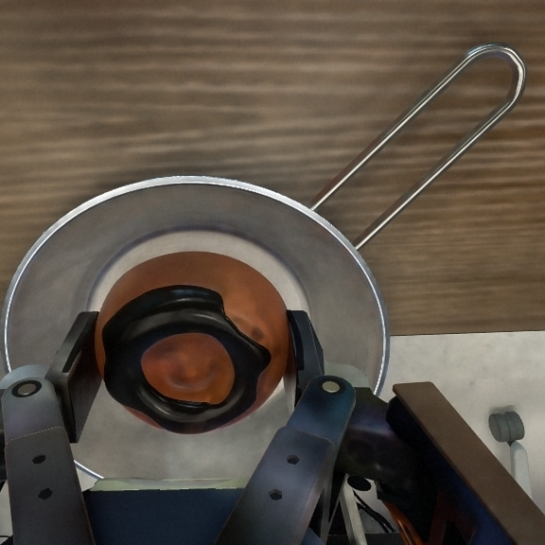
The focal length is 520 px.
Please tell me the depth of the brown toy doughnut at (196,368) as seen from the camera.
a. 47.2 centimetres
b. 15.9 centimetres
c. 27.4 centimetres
b
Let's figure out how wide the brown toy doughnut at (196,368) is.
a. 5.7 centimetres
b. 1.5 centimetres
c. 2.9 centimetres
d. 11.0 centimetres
a
